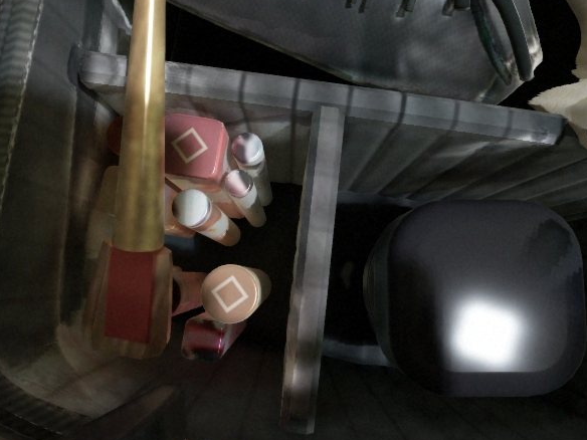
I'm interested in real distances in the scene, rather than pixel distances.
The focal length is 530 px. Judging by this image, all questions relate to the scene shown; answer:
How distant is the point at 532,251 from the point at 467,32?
7.8cm

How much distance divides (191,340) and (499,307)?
0.337 ft

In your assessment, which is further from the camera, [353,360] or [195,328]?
[353,360]

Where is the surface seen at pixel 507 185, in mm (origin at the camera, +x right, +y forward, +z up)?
(86, 214, 14)

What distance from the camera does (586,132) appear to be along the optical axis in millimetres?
145

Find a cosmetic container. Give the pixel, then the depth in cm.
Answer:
(118,323), 15.5 cm

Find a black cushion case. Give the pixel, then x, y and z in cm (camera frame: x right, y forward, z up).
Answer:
[465, 327], at (5.8, 17.9, -3.6)

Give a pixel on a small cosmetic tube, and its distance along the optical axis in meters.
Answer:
(186, 202), 0.167 meters

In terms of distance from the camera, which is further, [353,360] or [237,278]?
[353,360]

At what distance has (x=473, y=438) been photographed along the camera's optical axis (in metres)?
0.167

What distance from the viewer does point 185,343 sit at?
0.562 feet

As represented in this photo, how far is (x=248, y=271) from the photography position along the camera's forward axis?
6.47 inches

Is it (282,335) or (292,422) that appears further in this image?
(282,335)

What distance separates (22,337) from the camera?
14.2 cm

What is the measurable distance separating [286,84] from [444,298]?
0.089 m

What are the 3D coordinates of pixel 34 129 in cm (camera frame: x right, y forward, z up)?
(-6.8, 14.1, 2.4)

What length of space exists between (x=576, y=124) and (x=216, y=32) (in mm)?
149

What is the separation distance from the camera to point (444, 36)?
0.150 meters

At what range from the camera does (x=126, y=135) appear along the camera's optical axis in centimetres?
14.5

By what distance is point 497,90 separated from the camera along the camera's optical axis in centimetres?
16.7
